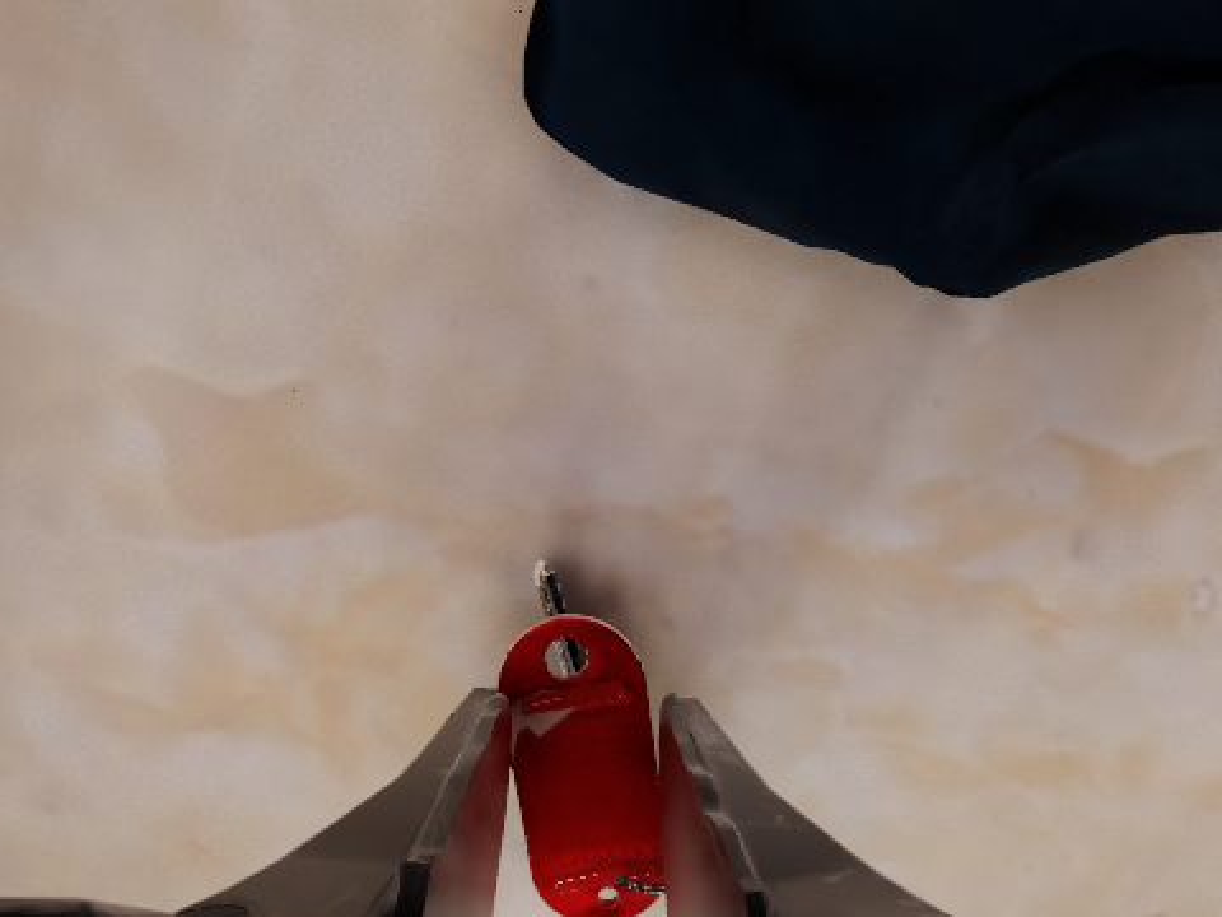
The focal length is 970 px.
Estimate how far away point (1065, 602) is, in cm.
17.0
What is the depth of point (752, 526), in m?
0.167
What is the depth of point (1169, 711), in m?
0.177
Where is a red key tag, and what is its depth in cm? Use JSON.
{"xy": [602, 722], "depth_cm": 14.5}
